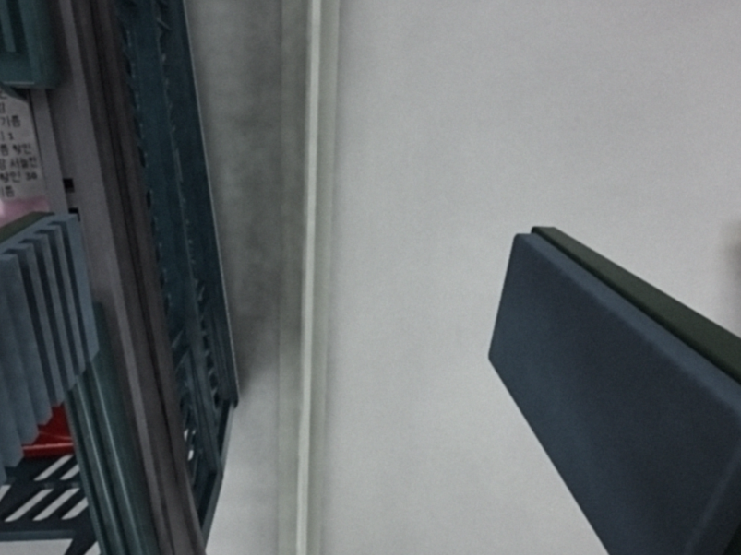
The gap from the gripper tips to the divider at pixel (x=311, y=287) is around 16.2 cm.
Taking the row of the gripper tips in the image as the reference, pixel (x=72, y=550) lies below it.
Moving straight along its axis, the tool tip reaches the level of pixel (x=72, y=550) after 6.1 cm.
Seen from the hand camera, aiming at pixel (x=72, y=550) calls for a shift down.
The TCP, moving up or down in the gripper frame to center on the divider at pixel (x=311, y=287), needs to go 6.4 cm down.
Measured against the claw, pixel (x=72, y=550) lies left.
